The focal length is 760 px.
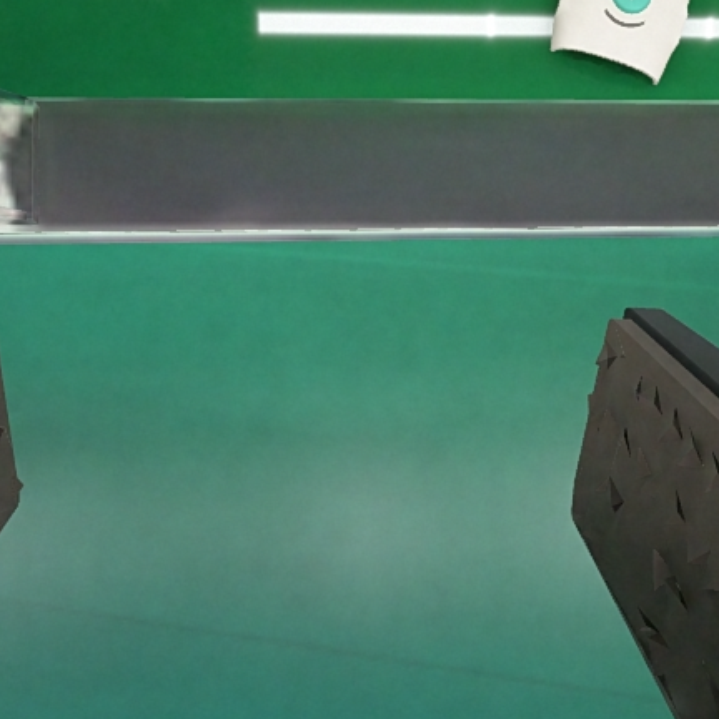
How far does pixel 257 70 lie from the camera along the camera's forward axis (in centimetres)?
23.0

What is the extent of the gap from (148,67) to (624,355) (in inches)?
7.78

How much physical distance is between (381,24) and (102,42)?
83mm

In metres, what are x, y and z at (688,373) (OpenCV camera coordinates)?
(0.028, 0.001, 0.065)

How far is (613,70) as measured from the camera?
0.236 metres

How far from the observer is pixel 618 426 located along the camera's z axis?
0.074 metres

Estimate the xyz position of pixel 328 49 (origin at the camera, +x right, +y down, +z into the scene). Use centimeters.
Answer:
(-0.9, -9.3, 23.2)

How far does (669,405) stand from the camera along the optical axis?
0.210ft

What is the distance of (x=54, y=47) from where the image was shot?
22.8 cm

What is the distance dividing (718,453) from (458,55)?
8.04 inches

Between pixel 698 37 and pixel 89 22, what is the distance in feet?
0.607

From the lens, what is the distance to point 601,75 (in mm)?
235

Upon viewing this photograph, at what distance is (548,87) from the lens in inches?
9.22

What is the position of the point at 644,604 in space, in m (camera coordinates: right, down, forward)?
(0.025, 0.022, 0.066)

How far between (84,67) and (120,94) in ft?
0.043

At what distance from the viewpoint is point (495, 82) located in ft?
0.766

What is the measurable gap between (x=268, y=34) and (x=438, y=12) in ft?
0.170

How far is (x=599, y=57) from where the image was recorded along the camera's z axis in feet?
0.774
